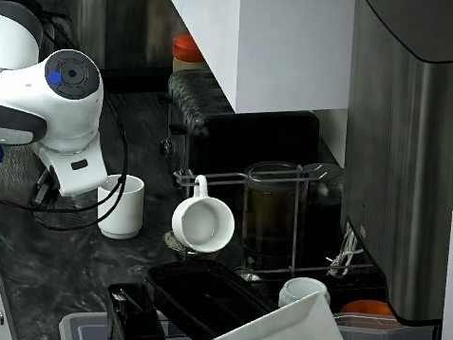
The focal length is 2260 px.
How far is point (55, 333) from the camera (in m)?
3.547
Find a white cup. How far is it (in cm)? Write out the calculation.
Pixel: (195, 225)
Endpoints: (188, 246), (219, 199)
Apparent size = sqrt((219 - 188)**2 + (246 - 199)**2) = 56 px
Actual size ~ 8.0 cm
Depth = focal length * actual size / apparent size = 2260 * 8.0 / 56 = 322.9 cm
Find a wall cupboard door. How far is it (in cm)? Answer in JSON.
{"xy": [217, 26], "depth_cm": 328.0}
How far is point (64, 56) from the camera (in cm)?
279.2
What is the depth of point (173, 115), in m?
4.057
